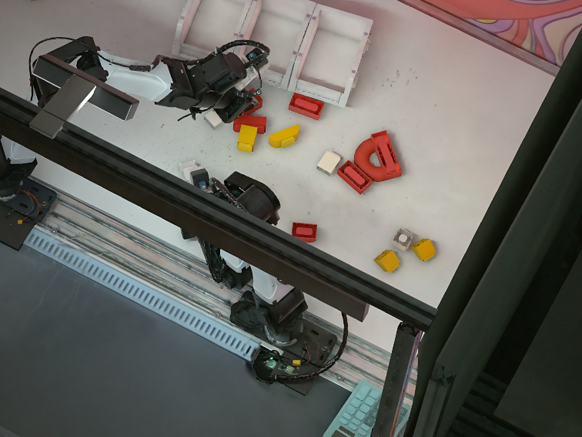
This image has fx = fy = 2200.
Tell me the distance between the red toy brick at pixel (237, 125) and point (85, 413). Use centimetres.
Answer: 65
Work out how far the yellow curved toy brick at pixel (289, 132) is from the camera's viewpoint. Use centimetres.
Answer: 428
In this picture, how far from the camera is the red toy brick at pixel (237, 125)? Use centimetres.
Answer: 428
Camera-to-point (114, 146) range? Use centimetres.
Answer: 321
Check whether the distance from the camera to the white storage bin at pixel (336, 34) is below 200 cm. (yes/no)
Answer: no
